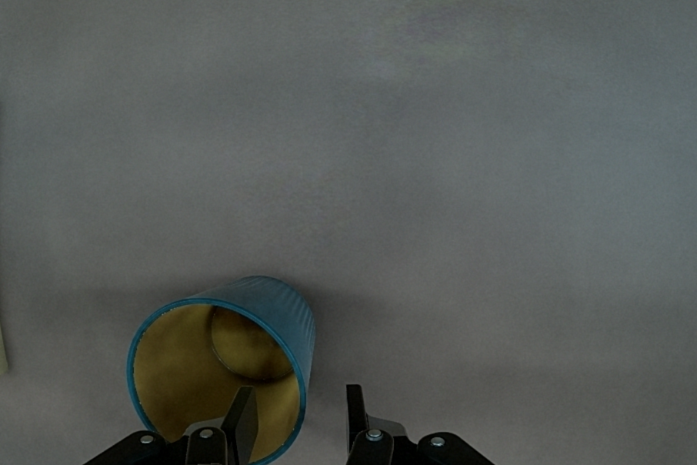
What is the forward (approach-axis) distance from the jaw tips to the point at <651, 443>?
[a] 11.3 cm
[b] 7.3 cm
-> b
The point at <651, 443> — how much sideways and how much up or down to line up?
[a] left 28.5 cm, then up 10.0 cm
[b] left 28.5 cm, then down 10.0 cm
[c] right 28.5 cm, then down 10.0 cm
[d] right 28.5 cm, then up 10.0 cm
-> c
how far left-right is the point at <520, 299> relative to the hand
[a] left 13.3 cm
[b] right 13.3 cm
-> b
